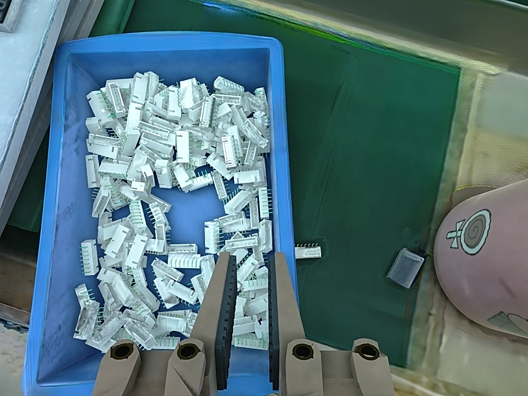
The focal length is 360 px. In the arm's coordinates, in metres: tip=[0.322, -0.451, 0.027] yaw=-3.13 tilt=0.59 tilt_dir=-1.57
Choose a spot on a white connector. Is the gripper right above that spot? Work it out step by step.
White connector: pixel (231, 164)
Where the gripper would land: (255, 273)
Error right in the picture ≈ -0.013 m
Error up in the picture ≈ 0.064 m
Picture right, in the arm's axes = (cos(yaw), sin(yaw)) = (cos(-3.13), sin(-3.13)) = (-1.000, -0.012)
Picture up, in the arm's axes = (-sin(yaw), cos(yaw)) = (0.012, -1.000)
Move = error right × picture right + error up × picture up = -0.013 × (-1.000, -0.012) + 0.064 × (0.012, -1.000) = (0.014, -0.064) m
Target = tip + move = (0.322, -0.451) + (0.014, -0.064) = (0.336, -0.515) m
Distance to move = √(0.014² + (-0.064)²) = 0.066 m
Lined up (within 0.02 m)? 0.066 ≥ 0.02, so no
